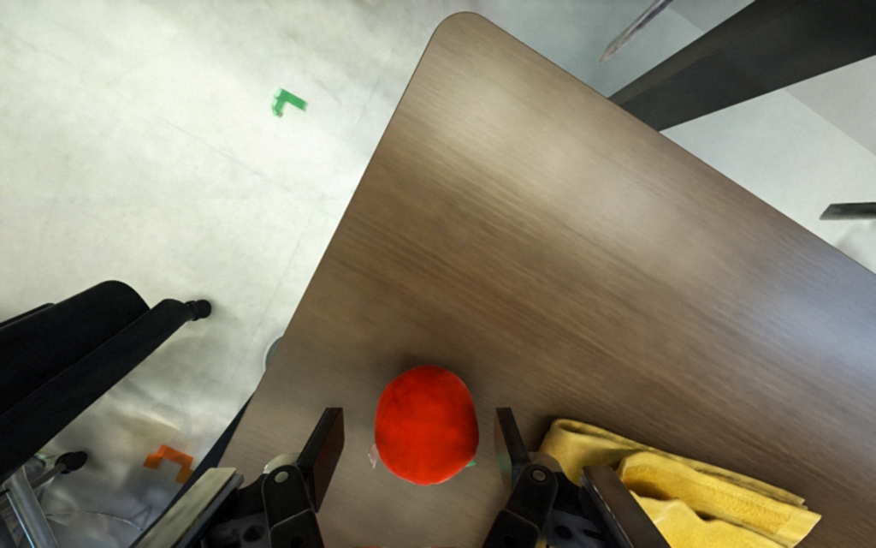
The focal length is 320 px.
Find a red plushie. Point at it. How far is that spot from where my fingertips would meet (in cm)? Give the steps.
Where the fingertips would meet: at (419, 413), depth ~ 16.2 cm
Red plushie: at (411, 431), depth ~ 13.3 cm
Ahead = object depth - fingertip depth = 13.3 - 16.2 = -2.9 cm
Right of the fingertips ~ -0.2 cm
Down from the fingertips ~ -0.5 cm
Distance = sqrt(ahead**2 + right**2 + down**2) = sqrt((-2.9)**2 + (-0.2)**2 + (-0.5)**2) = 2.9 cm
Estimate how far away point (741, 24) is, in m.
0.303
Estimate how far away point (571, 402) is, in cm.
18.1
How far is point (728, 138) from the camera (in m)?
0.817
